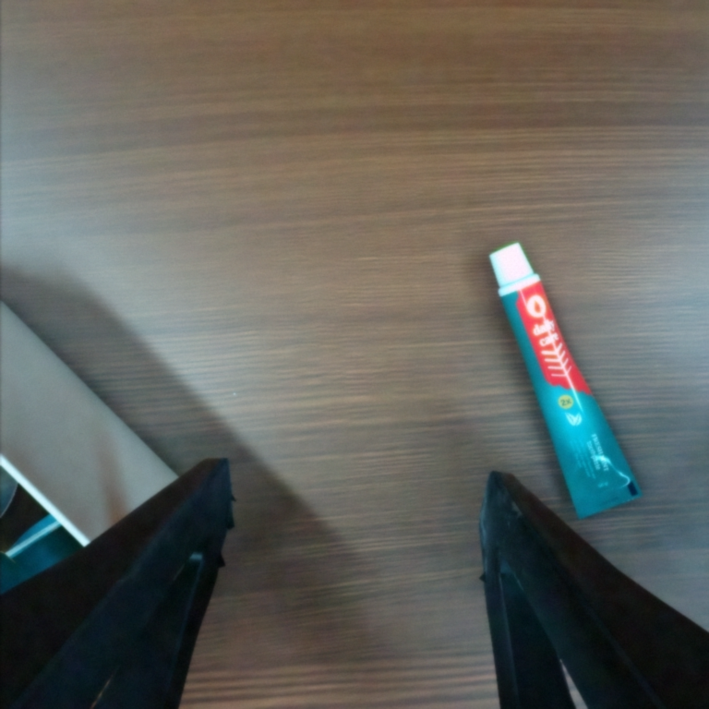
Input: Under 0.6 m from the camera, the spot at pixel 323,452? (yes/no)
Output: Yes.
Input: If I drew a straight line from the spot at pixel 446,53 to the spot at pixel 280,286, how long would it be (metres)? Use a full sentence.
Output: The distance separating the spot at pixel 446,53 and the spot at pixel 280,286 is roughly 0.153 m.
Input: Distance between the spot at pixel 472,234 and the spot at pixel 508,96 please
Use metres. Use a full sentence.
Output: Between the spot at pixel 472,234 and the spot at pixel 508,96, the distance is 0.077 m.
